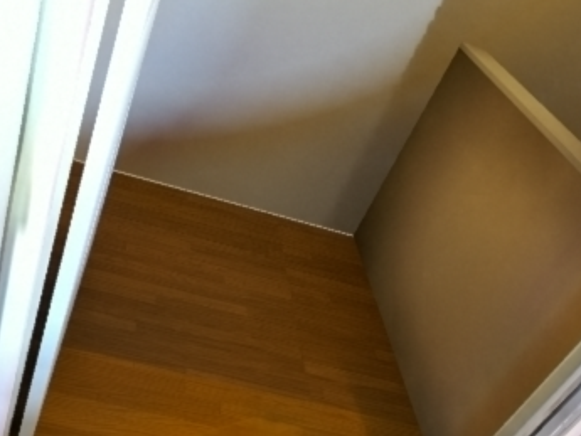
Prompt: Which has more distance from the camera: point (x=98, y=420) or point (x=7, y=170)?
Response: point (x=98, y=420)

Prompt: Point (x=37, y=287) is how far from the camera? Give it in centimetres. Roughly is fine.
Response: 120

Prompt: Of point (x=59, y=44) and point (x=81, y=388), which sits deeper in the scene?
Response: point (x=81, y=388)

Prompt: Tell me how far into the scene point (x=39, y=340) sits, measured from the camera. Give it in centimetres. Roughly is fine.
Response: 198

